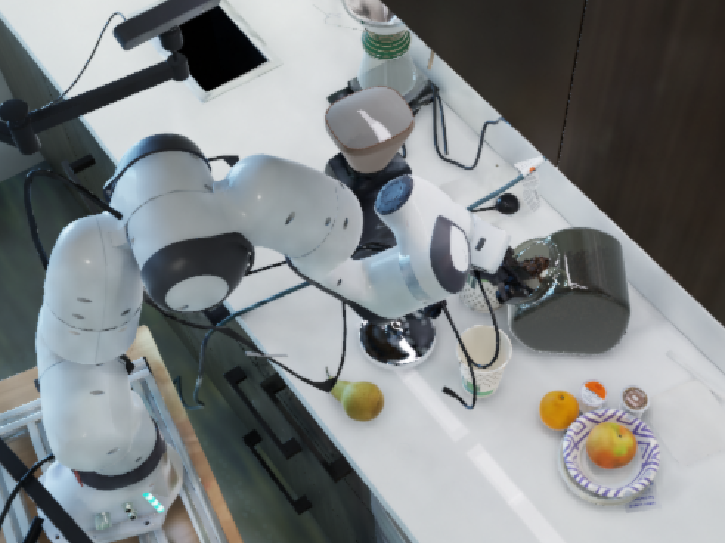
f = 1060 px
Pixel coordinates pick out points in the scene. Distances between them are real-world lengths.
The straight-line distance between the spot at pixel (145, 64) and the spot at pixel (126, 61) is four centimetres.
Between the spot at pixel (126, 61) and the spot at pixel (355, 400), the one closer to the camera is the spot at pixel (355, 400).
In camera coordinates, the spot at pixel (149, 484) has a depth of one hundred sixty-two centimetres.
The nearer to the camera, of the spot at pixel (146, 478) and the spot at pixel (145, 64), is the spot at pixel (146, 478).
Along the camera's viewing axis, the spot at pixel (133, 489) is one hundred sixty-one centimetres out.
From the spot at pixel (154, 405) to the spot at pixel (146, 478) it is twenty-three centimetres.
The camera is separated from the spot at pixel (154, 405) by one hundred eighty-two centimetres.
